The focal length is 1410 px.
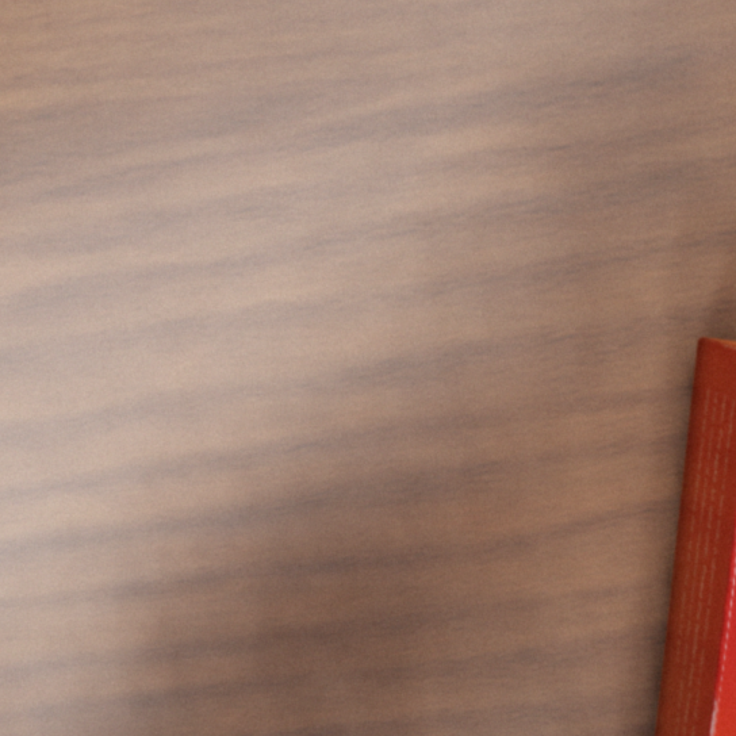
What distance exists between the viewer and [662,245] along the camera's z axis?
218 millimetres

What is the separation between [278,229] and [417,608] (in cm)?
6.3

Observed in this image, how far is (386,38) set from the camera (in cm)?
21.4

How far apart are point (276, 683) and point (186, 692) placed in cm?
1.4

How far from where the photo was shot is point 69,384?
8.54 inches

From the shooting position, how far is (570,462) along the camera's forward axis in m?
0.22

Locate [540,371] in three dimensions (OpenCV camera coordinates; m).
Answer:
(0.027, 0.001, 0.219)

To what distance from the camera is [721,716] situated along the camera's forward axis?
0.640 ft

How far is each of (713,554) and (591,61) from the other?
0.247 feet

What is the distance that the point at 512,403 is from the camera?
22.0 centimetres

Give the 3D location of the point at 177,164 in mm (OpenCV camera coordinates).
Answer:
(-29, -31, 214)

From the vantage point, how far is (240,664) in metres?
0.22

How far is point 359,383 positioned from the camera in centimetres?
21.8

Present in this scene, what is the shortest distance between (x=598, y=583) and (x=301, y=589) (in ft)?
0.15

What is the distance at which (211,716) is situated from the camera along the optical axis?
222 millimetres

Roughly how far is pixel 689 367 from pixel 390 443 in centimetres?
4.7

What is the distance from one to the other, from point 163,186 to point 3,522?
5.8cm

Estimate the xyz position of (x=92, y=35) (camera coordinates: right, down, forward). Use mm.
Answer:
(-42, -51, 212)
